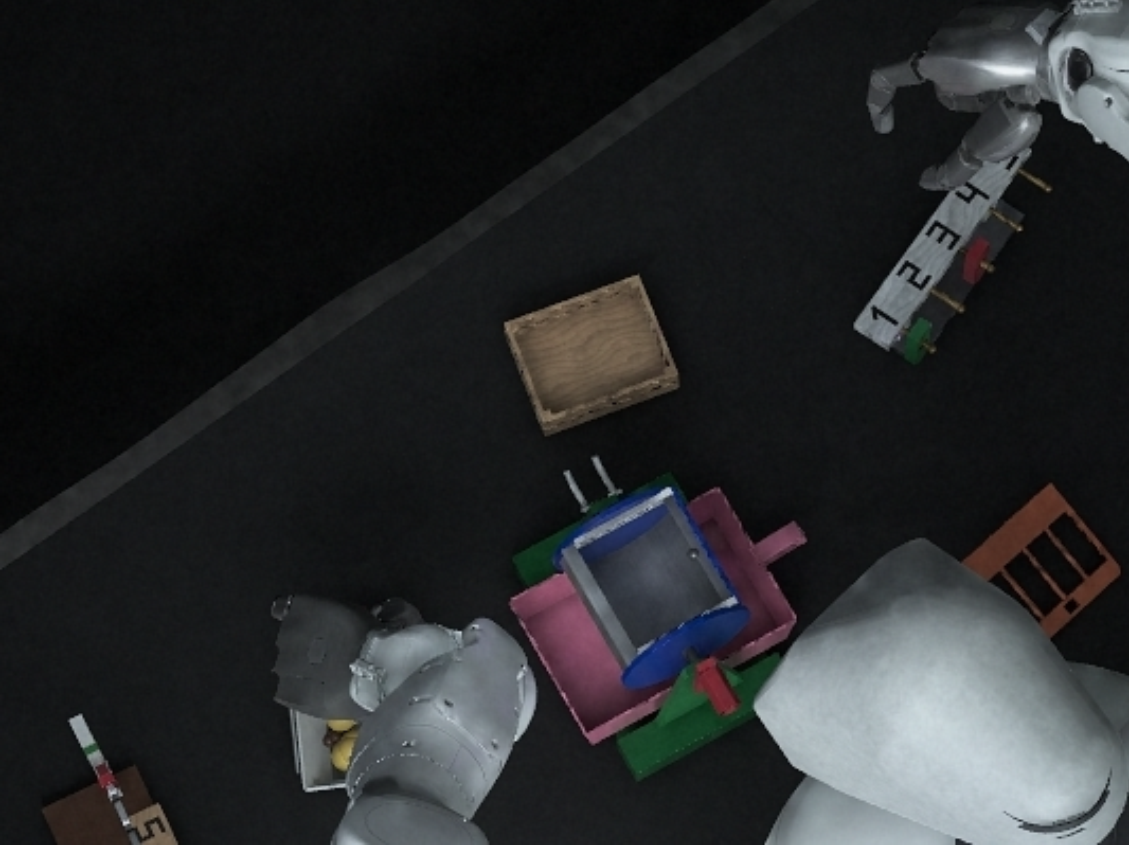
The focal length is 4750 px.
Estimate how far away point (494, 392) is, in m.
3.713
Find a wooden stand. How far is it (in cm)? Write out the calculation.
Pixel: (123, 799)
Endpoints: (46, 819), (139, 773)
Span in pixels = √((139 - 46)² + (819 - 773)²) = 104 px
Physical span ≈ 7.8 cm
Depth = focal length × physical span / span in pixels = 4750 × 7.8 / 104 = 356.2 cm
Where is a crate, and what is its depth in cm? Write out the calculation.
Pixel: (608, 320)
Endpoints: (571, 298), (612, 410)
Span in pixels = √((612 - 571)² + (410 - 298)²) = 119 px
Physical span ≈ 9.3 cm
Depth = focal length × physical span / span in pixels = 4750 × 9.3 / 119 = 371.2 cm
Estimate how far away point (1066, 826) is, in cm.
287.7
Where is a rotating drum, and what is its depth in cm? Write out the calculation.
Pixel: (666, 604)
Endpoints: (565, 472), (717, 736)
Span in pixels = √((717 - 565)² + (736 - 472)²) = 305 px
Physical span ≈ 23.5 cm
Depth = focal length × physical span / span in pixels = 4750 × 23.5 / 305 = 366.0 cm
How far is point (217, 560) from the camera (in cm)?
367.3
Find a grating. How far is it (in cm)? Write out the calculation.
Pixel: (996, 545)
Endpoints: (1006, 522), (1084, 607)
Span in pixels = √((1084 - 1006)² + (607 - 522)²) = 115 px
Physical span ≈ 9.0 cm
Depth = focal length × physical span / span in pixels = 4750 × 9.0 / 115 = 371.7 cm
